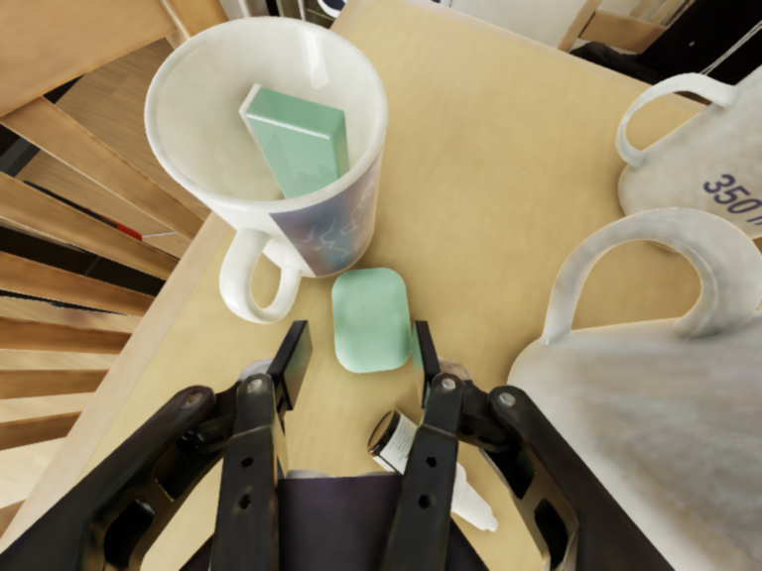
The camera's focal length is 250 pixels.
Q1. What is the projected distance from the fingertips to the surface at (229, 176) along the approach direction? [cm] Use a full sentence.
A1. Only counting the approach direction, the surface at (229, 176) is forward of the fingertip plane by 2.0 cm.

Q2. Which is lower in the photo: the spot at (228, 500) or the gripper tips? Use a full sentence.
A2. In the photo, the spot at (228, 500) appears lower than the gripper tips.

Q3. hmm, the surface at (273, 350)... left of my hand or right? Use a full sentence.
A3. In this image, the surface at (273, 350) sits on the gripper's left.

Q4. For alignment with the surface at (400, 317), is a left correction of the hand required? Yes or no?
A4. No.

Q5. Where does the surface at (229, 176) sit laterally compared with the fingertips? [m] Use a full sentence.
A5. Lining my fingers up with the surface at (229, 176) takes a sideways move of 0.063 m left.

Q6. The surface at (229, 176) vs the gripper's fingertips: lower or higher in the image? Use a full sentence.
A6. The surface at (229, 176) is higher in the image.

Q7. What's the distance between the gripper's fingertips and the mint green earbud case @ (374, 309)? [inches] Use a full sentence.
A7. The mint green earbud case @ (374, 309) sits 0.5 in from the gripper's fingertips.

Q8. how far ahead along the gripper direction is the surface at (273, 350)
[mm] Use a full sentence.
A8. The surface at (273, 350) lies ahead of the gripper tips, along the gripper axis, by 6 mm.

